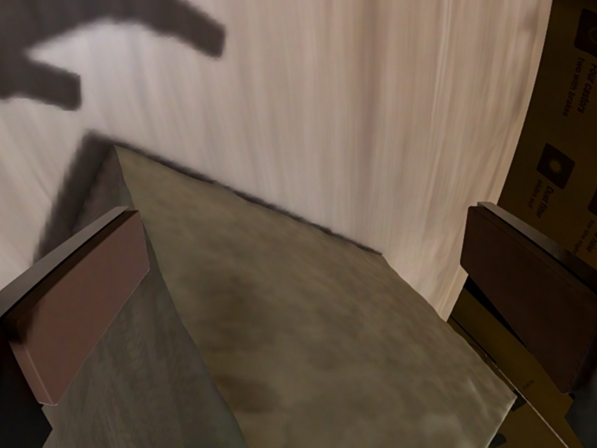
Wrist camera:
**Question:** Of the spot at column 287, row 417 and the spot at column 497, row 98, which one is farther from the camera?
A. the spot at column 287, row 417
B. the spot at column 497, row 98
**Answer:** B.

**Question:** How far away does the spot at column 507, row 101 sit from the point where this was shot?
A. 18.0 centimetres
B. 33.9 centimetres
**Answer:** B.

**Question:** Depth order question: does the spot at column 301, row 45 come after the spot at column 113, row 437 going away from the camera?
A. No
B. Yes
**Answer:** B.

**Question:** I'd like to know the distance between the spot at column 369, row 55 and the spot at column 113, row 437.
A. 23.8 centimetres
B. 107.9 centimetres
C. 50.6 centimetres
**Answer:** A.

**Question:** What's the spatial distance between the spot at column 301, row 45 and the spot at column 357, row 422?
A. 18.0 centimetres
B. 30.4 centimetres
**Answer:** A.

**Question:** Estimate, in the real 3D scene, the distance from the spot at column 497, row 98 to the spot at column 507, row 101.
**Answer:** 2.5 centimetres

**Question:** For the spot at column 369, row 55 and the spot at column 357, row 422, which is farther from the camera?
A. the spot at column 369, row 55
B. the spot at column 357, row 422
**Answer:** A.

